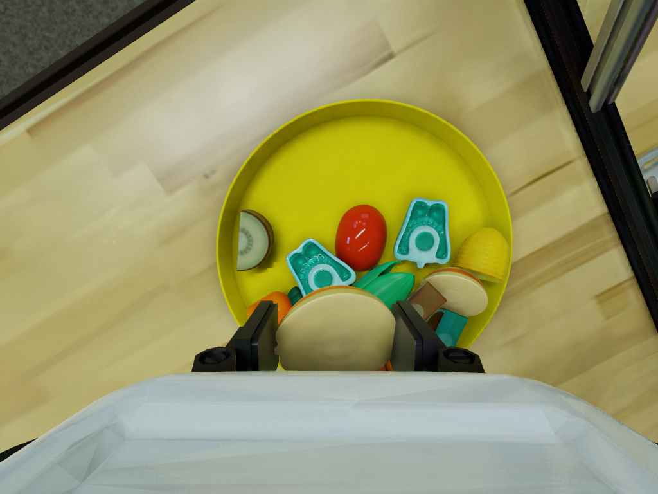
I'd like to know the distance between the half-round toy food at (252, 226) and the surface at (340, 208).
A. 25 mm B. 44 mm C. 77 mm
C. 77 mm

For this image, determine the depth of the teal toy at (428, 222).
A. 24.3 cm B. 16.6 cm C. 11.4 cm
A. 24.3 cm

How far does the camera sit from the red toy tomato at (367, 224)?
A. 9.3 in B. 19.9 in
A. 9.3 in

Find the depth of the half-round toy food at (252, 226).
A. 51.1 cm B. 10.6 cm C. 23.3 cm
C. 23.3 cm

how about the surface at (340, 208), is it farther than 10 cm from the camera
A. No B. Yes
B. Yes

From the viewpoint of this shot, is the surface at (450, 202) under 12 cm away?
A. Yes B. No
B. No

